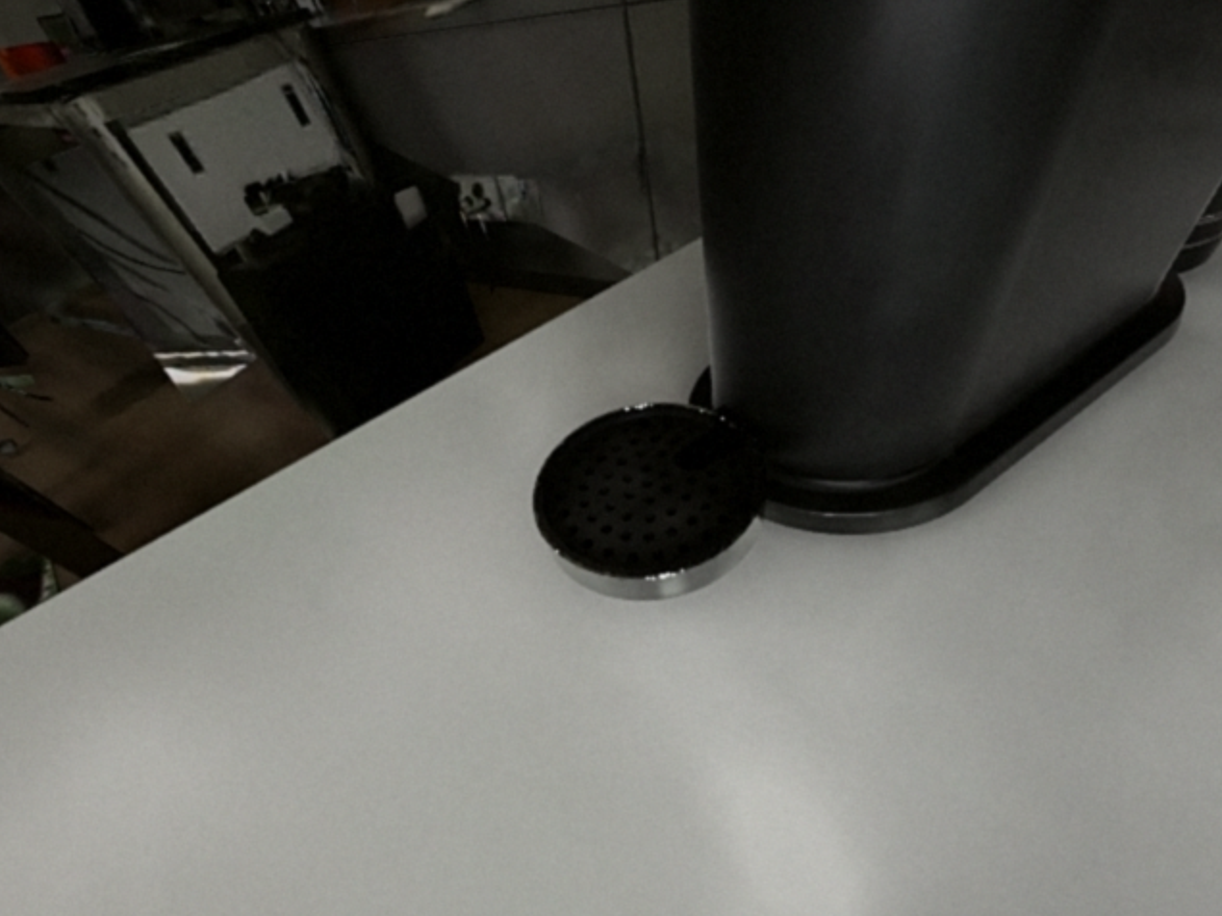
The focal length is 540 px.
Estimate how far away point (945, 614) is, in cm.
18.9
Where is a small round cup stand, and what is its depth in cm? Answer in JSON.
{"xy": [614, 501], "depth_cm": 20.6}
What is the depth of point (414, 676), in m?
0.21
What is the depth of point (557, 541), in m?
0.19
